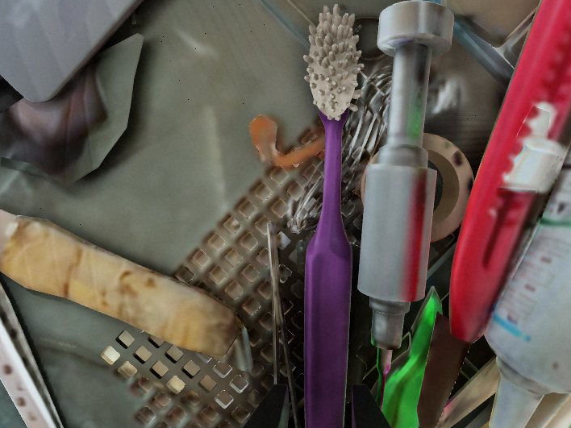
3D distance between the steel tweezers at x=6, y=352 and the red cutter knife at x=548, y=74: 177 mm
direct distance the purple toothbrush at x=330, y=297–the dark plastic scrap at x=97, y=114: 91 mm
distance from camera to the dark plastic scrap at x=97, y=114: 129 mm
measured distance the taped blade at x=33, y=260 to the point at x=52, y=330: 25 mm
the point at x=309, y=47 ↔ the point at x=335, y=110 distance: 26 mm
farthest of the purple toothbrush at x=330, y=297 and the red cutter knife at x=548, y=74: The purple toothbrush
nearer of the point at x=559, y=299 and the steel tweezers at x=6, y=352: The point at x=559, y=299
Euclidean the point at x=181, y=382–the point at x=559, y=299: 120 mm
